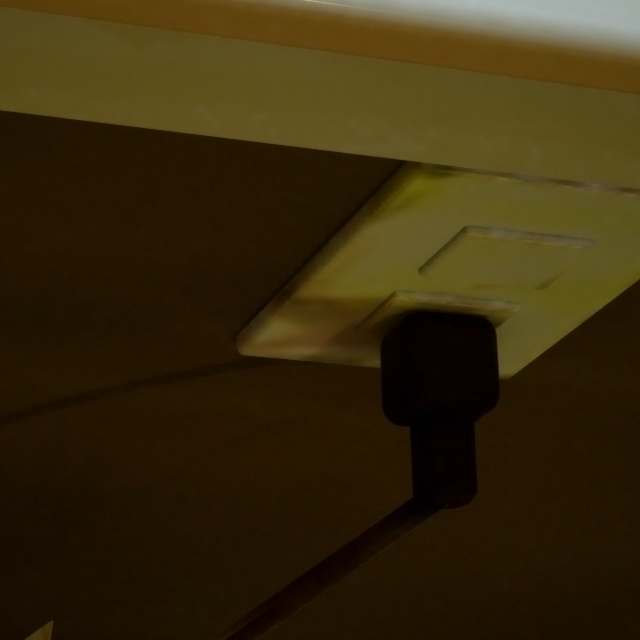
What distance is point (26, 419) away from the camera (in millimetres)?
673

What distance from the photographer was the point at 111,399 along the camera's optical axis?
25.96 inches

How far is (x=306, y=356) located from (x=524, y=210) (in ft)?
0.327

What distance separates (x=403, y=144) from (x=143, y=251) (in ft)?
0.385

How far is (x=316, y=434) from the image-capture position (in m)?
0.693

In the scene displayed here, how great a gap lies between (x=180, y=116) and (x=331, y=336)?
0.542 ft

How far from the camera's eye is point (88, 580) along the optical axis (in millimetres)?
831

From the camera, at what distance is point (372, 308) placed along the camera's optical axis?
588 millimetres

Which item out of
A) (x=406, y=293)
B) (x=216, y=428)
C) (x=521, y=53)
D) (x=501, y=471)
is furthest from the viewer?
(x=501, y=471)

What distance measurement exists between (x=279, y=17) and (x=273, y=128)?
0.234ft

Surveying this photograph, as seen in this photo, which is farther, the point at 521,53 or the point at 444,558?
the point at 444,558

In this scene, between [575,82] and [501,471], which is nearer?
[575,82]

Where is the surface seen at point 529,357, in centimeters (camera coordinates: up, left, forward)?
(-0.9, -5.2, 62.4)

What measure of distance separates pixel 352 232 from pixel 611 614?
0.385 metres

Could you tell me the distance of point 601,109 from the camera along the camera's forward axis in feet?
1.478

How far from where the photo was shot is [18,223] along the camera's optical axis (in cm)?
54.7

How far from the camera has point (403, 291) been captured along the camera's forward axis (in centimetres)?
57.8

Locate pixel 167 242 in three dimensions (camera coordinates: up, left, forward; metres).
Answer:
(0.017, 0.034, 0.560)

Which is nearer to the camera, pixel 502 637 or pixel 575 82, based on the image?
pixel 575 82

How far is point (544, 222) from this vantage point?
0.543 metres

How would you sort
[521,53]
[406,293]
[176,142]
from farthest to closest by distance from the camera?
[406,293]
[176,142]
[521,53]

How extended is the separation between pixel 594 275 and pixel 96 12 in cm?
22.0

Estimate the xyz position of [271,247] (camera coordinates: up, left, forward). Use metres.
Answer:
(0.016, 0.011, 0.564)
